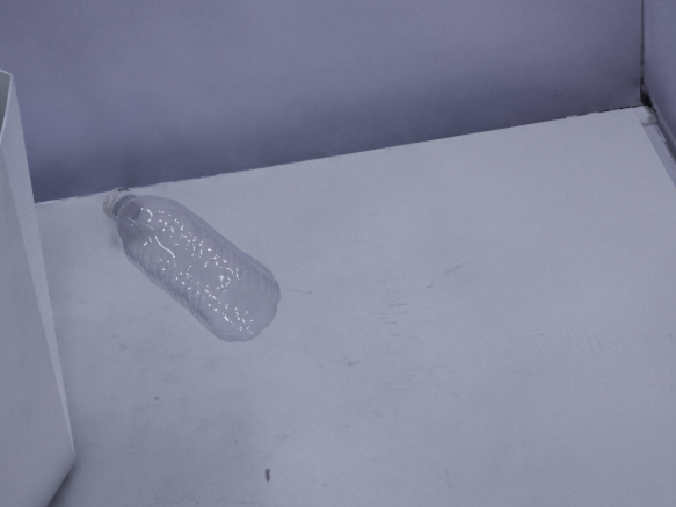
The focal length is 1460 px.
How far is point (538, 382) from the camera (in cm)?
103.7
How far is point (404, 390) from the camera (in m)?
1.05
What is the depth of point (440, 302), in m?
1.13
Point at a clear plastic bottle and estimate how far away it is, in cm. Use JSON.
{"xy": [229, 309], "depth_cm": 109.1}
